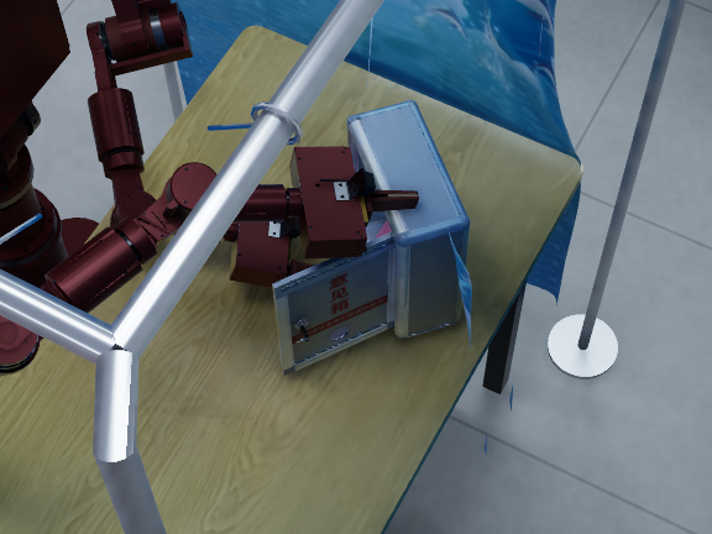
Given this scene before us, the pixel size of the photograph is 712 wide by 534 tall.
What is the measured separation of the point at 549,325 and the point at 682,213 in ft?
1.325

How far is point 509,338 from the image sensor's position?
2635mm

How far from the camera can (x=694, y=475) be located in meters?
2.757

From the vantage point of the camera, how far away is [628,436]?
2798 millimetres

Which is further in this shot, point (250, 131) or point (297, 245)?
point (297, 245)

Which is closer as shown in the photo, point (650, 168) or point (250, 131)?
point (250, 131)

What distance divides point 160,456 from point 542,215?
67.4 centimetres

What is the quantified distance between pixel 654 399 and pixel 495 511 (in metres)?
0.398

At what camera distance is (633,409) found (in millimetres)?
2827

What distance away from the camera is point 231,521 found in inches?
76.56

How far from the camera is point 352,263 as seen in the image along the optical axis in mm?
1860

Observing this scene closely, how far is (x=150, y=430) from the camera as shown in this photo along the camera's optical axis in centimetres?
201.2

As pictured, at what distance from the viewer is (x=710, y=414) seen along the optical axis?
2.820m

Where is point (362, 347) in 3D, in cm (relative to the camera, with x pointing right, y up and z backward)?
(1.0, -11.6, -207.3)

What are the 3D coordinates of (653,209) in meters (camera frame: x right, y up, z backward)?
(0.632, 0.122, -3.060)

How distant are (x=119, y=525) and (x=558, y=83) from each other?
168.1 cm

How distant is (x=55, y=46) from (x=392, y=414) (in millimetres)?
681

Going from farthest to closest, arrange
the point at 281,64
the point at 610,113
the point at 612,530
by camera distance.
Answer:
the point at 610,113 > the point at 612,530 > the point at 281,64

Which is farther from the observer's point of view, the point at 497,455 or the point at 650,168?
the point at 650,168

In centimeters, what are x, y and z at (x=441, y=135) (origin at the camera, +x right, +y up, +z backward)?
(13.5, 20.6, -225.9)

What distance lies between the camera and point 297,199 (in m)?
1.796

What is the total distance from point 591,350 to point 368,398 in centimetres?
96.0

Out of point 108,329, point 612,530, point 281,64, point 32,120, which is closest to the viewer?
point 108,329
